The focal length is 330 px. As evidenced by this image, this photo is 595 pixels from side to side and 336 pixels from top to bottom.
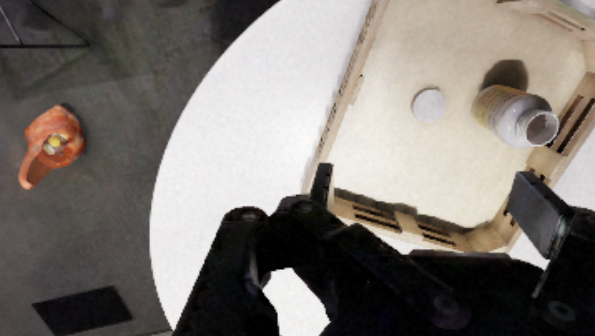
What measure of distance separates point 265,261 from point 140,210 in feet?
5.615

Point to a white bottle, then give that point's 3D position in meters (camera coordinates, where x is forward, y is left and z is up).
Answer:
(504,112), at (0.303, -0.210, 0.056)

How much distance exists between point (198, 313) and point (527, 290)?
0.267ft

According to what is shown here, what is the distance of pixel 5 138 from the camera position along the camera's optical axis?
1554mm

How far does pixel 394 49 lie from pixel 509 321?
33.5cm

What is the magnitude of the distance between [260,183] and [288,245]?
320 mm

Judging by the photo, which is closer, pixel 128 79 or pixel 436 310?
pixel 436 310

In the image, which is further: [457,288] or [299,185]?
[299,185]

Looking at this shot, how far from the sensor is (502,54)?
346 mm

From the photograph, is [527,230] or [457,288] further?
[527,230]

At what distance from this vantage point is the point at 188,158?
0.421 m

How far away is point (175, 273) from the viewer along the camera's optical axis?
49.2cm

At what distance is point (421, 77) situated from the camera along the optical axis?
1.190ft

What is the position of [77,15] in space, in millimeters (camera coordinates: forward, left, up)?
(1357, 804, 570)

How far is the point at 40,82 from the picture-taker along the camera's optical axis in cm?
145.8

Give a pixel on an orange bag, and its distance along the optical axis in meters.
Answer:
(72, 132), 1.457 meters

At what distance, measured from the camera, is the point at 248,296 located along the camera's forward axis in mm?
80

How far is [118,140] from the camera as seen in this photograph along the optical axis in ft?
5.041

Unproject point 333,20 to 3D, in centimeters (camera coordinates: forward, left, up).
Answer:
(34.9, -4.1, 15.8)
